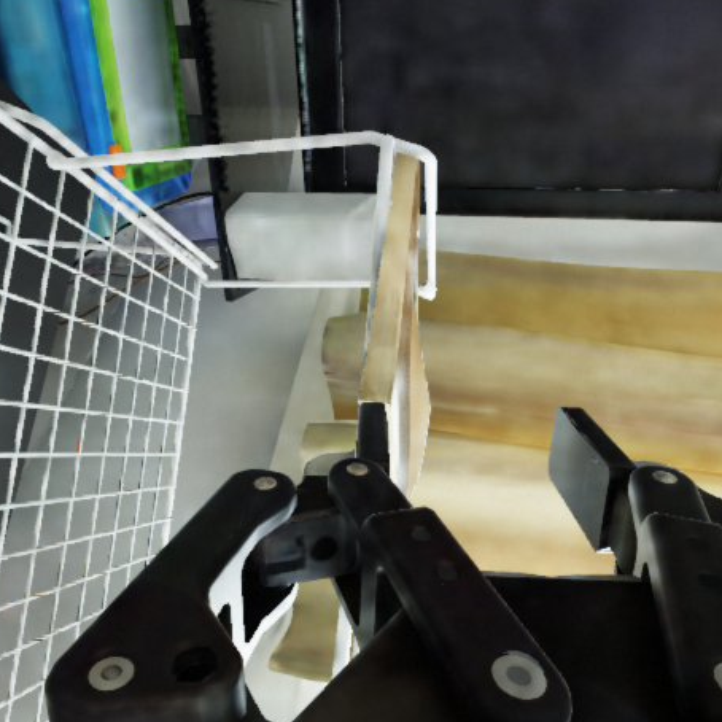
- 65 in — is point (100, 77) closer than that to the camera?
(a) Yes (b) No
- a
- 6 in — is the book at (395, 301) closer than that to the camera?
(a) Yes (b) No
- b
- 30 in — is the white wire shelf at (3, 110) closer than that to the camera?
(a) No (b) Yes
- b
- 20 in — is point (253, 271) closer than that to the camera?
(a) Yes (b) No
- b
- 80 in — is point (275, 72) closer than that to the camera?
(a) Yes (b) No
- a
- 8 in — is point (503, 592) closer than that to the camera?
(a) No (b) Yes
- b
